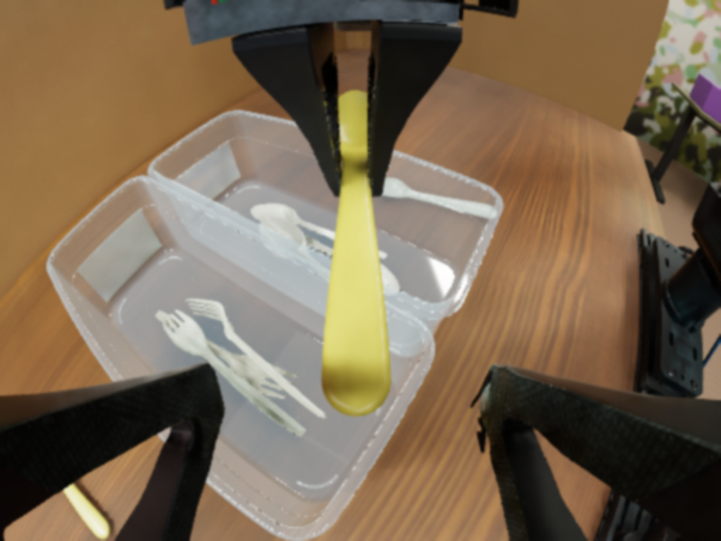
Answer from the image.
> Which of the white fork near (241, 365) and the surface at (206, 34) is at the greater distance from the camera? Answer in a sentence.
Of the two, the white fork near (241, 365) and the surface at (206, 34), the farther is the white fork near (241, 365).
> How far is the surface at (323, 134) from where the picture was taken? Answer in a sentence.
Relative to the camera, the surface at (323, 134) sits at a depth of 10.3 centimetres.
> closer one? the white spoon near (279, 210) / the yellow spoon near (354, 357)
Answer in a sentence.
Depth-wise, of the white spoon near (279, 210) and the yellow spoon near (354, 357), the nearer is the yellow spoon.
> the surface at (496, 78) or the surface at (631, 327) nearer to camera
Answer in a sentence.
Of the surface at (496, 78) and the surface at (631, 327), the shallower in depth is the surface at (631, 327).
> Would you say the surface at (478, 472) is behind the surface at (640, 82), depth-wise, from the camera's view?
No
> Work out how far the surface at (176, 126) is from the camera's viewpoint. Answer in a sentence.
The z-distance from the camera to the surface at (176, 126) is 48.2 centimetres.
